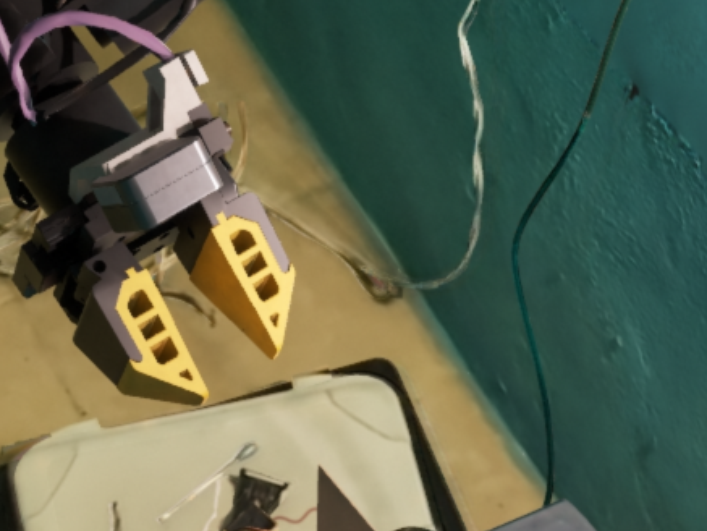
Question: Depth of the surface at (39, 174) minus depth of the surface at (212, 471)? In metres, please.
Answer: -0.58

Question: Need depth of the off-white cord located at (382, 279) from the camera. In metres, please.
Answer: 1.88

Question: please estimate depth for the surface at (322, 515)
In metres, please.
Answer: 1.11

